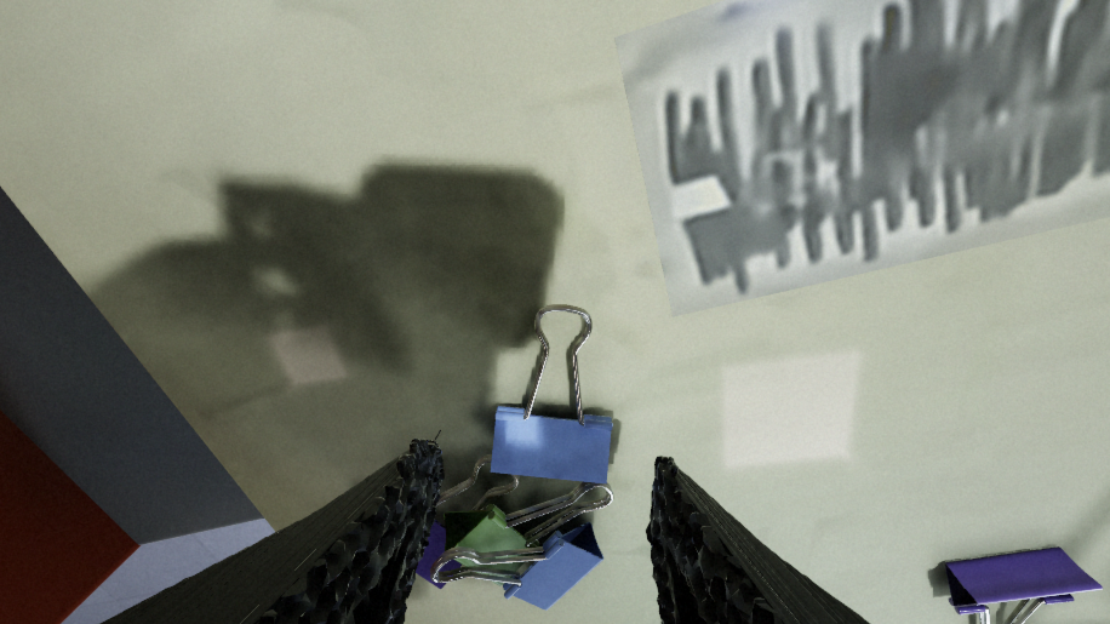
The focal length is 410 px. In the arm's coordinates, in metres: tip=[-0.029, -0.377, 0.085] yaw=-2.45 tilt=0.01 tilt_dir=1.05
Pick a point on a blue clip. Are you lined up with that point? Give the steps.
Blue clip: pixel (522, 433)
Spot straight below the gripper: (549, 424)
Gap right in the image ≈ -0.008 m
Gap up in the image ≈ -0.003 m
Image right, in the arm's axes = (cos(yaw), sin(yaw)) = (cos(-2.45), sin(-2.45)) = (-0.770, -0.638)
Image up, in the arm's axes = (-sin(yaw), cos(yaw)) = (0.638, -0.770)
Move = gap right × image right + gap up × image up = -0.008 × (-0.770, -0.638) + (-0.003) × (0.638, -0.770) = (0.004, 0.007) m
Goal = tip + move = (-0.029, -0.377) + (0.004, 0.007) = (-0.025, -0.370) m
Length of the move = √(0.004² + 0.007²) = 0.008 m
Lined up (within 0.02 m)? 0.008 < 0.02, so yes
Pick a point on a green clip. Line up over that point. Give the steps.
Green clip: pixel (499, 536)
Spot straight below the gripper: (549, 424)
Gap right in the image ≈ -0.013 m
Gap up in the image ≈ -0.039 m
Image right, in the arm's axes = (cos(yaw), sin(yaw)) = (cos(-2.45), sin(-2.45)) = (-0.770, -0.638)
Image up, in the arm's axes = (-sin(yaw), cos(yaw)) = (0.638, -0.770)
Move = gap right × image right + gap up × image up = -0.013 × (-0.770, -0.638) + (-0.039) × (0.638, -0.770) = (-0.015, 0.038) m
Goal = tip + move = (-0.029, -0.377) + (-0.015, 0.038) = (-0.044, -0.339) m
Length of the move = √((-0.015)² + 0.038²) = 0.041 m
Lined up already (within 0.02 m)? 0.041 ≥ 0.02, so no
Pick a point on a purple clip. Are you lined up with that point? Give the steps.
Purple clip: pixel (1052, 584)
Spot straight below the gripper: (549, 424)
Gap right in the image ≈ 0.153 m
Gap up in the image ≈ -0.038 m
Image right, in the arm's axes = (cos(yaw), sin(yaw)) = (cos(-2.45), sin(-2.45)) = (-0.770, -0.638)
Image up, in the arm's axes = (-sin(yaw), cos(yaw)) = (0.638, -0.770)
Move = gap right × image right + gap up × image up = 0.153 × (-0.770, -0.638) + (-0.038) × (0.638, -0.770) = (-0.142, -0.068) m
Goal = tip + move = (-0.029, -0.377) + (-0.142, -0.068) = (-0.171, -0.445) m
Length of the move = √((-0.142)² + (-0.068)²) = 0.157 m
Lined up (within 0.02 m)? 0.157 ≥ 0.02, so no
